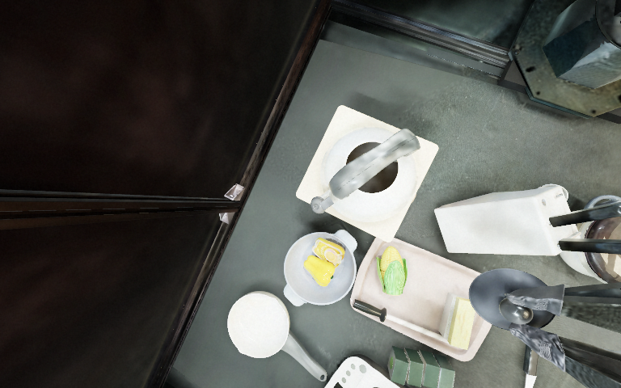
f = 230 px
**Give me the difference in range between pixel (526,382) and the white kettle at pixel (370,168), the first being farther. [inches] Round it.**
7

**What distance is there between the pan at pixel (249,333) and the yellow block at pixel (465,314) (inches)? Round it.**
15

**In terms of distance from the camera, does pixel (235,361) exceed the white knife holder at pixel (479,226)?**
Yes.

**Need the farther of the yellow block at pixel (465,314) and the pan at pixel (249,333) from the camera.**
pan

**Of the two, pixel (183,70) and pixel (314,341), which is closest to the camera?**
pixel (183,70)

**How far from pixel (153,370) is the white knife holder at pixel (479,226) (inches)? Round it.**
26

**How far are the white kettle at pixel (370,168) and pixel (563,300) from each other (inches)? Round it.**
6

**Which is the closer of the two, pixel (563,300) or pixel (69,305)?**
pixel (563,300)

